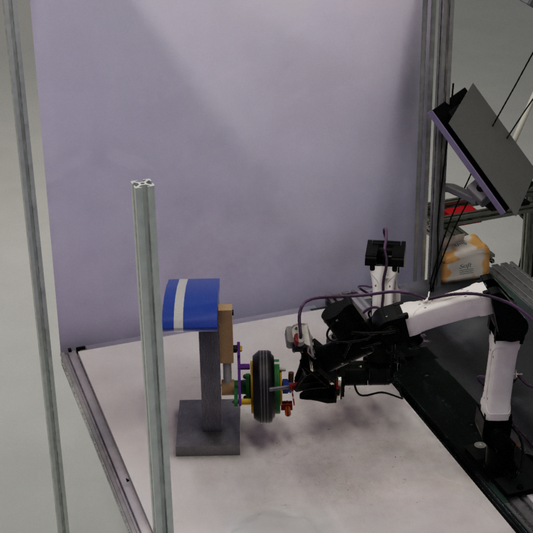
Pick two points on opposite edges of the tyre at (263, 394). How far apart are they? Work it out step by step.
True span ≈ 16.4 cm
Edges: (263, 350), (264, 423)
Apparent span = sqrt((264 - 263)^2 + (423 - 350)^2) = 73 px
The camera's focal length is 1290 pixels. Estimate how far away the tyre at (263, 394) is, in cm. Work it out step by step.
Depth = focal length * true span / apparent span = 1290 * 16.4 / 73 = 289.8 cm
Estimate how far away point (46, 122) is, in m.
3.160
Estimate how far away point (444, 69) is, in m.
3.386
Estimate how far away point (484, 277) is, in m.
2.676
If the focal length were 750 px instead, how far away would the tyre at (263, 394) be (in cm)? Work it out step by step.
Depth = focal length * true span / apparent span = 750 * 16.4 / 73 = 168.5 cm
